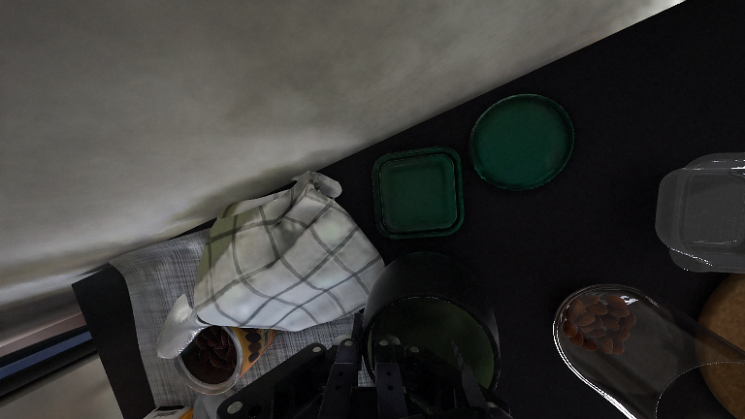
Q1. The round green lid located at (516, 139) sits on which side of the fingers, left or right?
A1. Right

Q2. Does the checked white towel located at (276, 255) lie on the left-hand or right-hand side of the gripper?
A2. Left

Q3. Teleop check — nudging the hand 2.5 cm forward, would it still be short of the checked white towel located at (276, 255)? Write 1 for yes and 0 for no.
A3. 1

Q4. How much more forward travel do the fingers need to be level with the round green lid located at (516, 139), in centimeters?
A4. Approximately 4.9 cm

